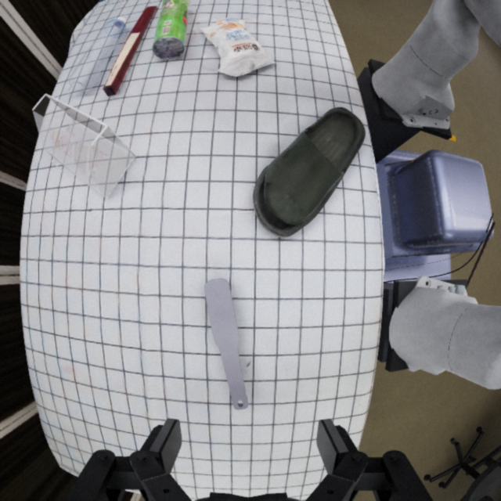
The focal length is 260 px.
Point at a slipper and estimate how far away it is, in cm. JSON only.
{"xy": [303, 182], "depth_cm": 35.6}
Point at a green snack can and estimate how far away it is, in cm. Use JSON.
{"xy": [167, 24], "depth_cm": 35.5}
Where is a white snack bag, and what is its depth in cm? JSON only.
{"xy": [236, 38], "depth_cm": 38.8}
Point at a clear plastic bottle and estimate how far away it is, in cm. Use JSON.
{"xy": [91, 63], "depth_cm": 36.0}
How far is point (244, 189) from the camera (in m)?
0.410
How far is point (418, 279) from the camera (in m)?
0.402
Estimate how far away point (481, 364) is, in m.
0.196
